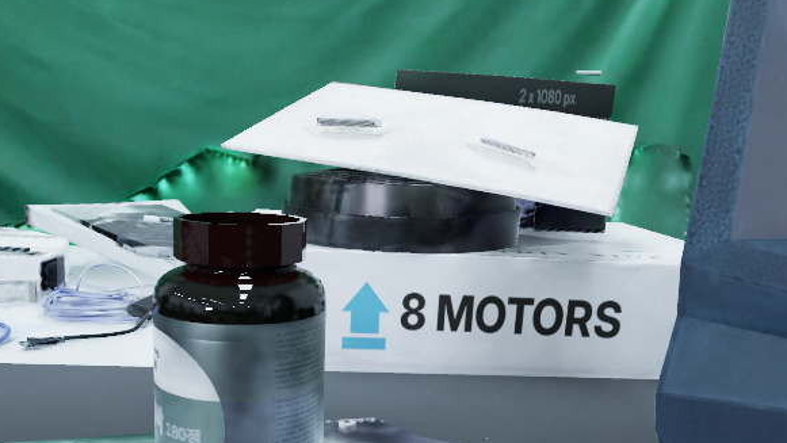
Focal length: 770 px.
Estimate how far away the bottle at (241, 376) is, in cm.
27.5
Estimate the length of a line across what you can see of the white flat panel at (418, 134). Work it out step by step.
Actual size ≈ 29.8 cm
Edge pixels: (280, 110), (625, 171)
Size in pixels = √((625 − 280)² + (171 − 110)²) = 350 px
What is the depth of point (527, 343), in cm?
57.8
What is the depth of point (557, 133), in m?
0.650
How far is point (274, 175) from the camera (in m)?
1.380
